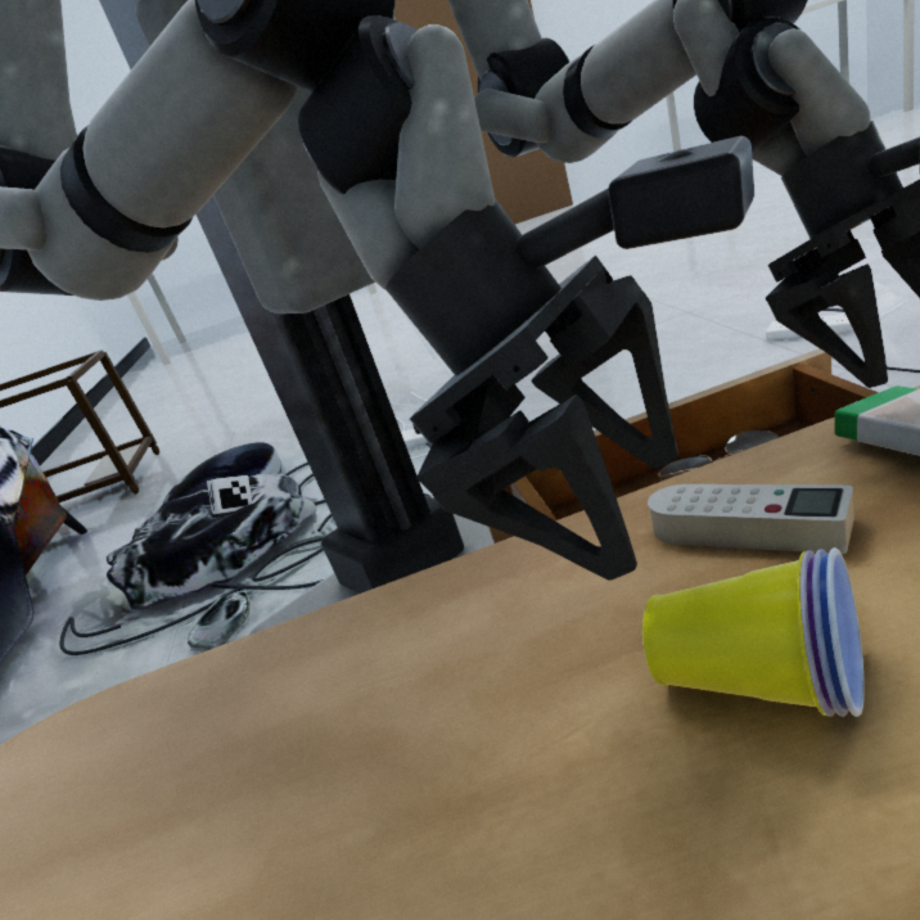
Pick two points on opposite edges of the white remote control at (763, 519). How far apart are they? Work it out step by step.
Physical size ≈ 12.1 cm
Opposite edges: (650, 519), (854, 519)
Size in pixels = 854 − 650 = 204 px
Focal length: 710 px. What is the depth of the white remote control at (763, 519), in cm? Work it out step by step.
Distance from the camera = focal length × physical size ÷ size in pixels = 710 × 12.1 ÷ 204 = 42.1 cm
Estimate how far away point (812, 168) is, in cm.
43.4
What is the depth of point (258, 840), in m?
0.36
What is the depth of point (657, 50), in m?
0.48
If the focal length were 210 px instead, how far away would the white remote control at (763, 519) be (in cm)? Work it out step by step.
Distance from the camera = focal length × physical size ÷ size in pixels = 210 × 12.1 ÷ 204 = 12.5 cm
